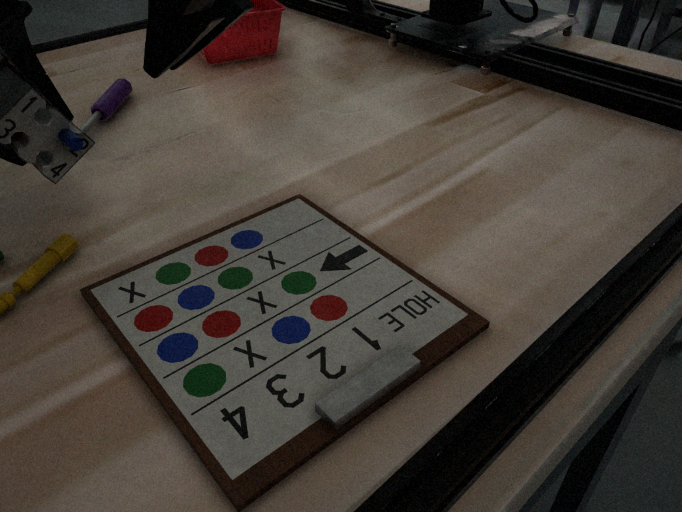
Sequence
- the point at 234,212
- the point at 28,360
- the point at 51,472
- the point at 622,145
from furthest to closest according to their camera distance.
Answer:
the point at 622,145 → the point at 234,212 → the point at 28,360 → the point at 51,472

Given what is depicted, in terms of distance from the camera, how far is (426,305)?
0.34m

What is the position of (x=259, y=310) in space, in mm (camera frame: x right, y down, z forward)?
(-49, 32, 337)

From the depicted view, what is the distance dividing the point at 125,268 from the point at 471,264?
0.760ft

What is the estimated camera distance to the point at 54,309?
347 mm

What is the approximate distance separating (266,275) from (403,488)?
0.559 ft

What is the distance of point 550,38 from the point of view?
74.8 centimetres

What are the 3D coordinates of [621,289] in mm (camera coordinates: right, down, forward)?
(163, 20, 328)

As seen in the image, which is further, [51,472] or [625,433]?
[625,433]

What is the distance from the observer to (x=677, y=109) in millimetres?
525

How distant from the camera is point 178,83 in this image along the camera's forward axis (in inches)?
24.90

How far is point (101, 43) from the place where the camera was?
74.3 cm

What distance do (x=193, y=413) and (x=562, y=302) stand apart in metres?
0.23

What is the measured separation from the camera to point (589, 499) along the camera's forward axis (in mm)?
1087

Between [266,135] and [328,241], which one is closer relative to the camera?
[328,241]

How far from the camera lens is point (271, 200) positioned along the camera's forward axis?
0.44 metres

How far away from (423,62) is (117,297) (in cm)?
48.4

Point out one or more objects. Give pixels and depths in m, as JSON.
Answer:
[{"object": "chart", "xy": [212, 321], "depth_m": 0.330}, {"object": "pin", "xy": [68, 135], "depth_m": 0.375}, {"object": "yellow peg", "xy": [69, 242], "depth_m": 0.381}]
